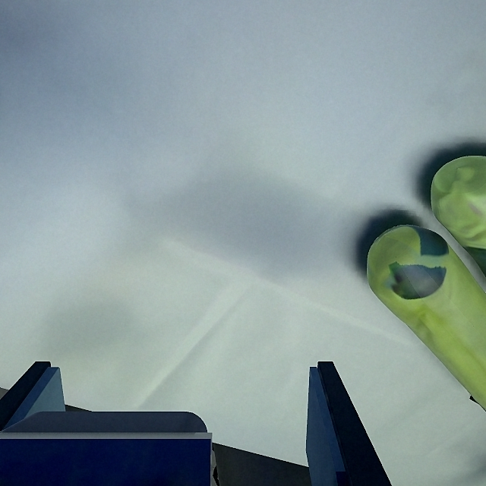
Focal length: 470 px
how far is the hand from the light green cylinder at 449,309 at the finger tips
Around 19.5 centimeters

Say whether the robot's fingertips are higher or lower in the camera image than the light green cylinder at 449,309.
Lower

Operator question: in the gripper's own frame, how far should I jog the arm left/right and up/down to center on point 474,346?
Right 16.2 centimeters, down 6.4 centimeters

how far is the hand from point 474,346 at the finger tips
Around 22.8 centimeters

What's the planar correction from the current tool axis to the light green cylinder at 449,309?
Right 13.7 centimeters, down 3.3 centimeters

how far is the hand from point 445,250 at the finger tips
Around 19.3 centimeters

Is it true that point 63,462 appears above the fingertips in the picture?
No

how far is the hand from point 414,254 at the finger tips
Around 17.3 centimeters

